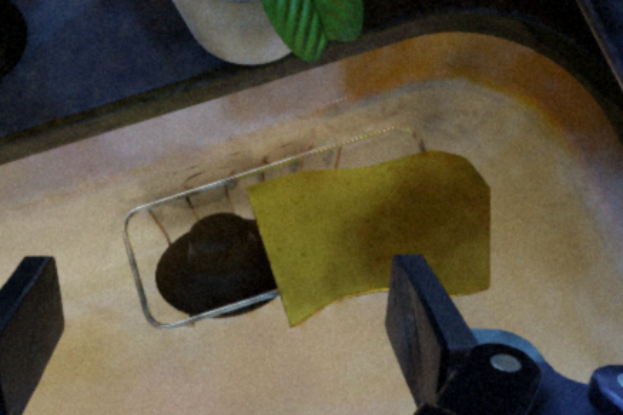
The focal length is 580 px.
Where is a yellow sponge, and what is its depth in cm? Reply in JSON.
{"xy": [438, 206], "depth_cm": 29.5}
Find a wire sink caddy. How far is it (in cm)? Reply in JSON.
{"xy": [341, 144], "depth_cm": 32.0}
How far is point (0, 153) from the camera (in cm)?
26.0
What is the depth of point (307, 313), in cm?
28.6
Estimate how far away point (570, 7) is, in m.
0.256
